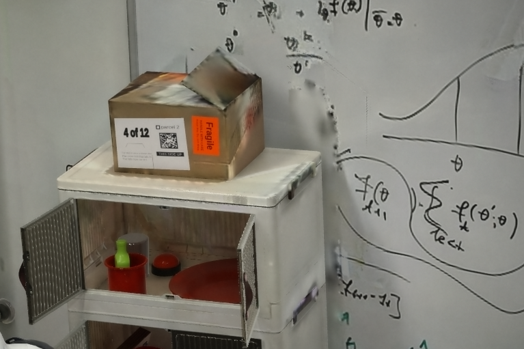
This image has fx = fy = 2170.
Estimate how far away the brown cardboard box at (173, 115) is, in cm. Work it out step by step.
Physical size ≈ 32.1 cm
Endpoints: (109, 118), (262, 111)
Size in the image = √((262 − 109)² + (118 − 111)²) = 153 px
Depth = focal length × physical size ÷ size in the image = 2170 × 32.1 ÷ 153 = 455.3 cm
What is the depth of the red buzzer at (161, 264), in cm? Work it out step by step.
Physical size ≈ 6.4 cm
Endpoints: (150, 264), (180, 264)
Size in the image = 180 − 150 = 30 px
Depth = focal length × physical size ÷ size in the image = 2170 × 6.4 ÷ 30 = 462.9 cm
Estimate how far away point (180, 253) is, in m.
4.656
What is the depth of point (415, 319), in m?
4.495
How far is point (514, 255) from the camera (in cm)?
430.2
